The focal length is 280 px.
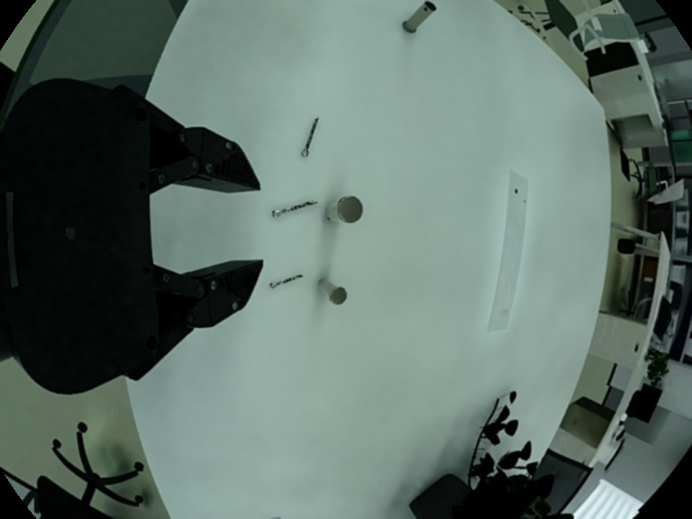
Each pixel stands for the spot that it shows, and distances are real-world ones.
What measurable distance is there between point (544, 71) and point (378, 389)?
2.584 ft

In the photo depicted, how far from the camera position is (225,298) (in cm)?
13.6

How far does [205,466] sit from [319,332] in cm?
29.0

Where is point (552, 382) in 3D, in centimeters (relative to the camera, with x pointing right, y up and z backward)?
(57.8, -34.4, -57.4)

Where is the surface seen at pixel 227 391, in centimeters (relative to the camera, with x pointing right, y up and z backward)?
(-15.2, -16.9, -30.7)

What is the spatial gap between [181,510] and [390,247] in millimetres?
593

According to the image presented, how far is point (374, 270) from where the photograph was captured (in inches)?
13.85

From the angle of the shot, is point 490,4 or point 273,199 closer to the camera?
point 273,199

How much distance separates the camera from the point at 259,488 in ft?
1.100

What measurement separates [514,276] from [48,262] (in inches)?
21.66

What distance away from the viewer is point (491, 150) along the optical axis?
1.306ft

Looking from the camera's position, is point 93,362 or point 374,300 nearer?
point 93,362

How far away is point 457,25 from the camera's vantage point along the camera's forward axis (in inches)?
13.99

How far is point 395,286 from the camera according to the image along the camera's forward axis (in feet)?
1.195

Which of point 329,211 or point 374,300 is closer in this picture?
point 329,211

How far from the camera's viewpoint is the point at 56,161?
0.034 meters

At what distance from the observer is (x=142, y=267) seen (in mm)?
65
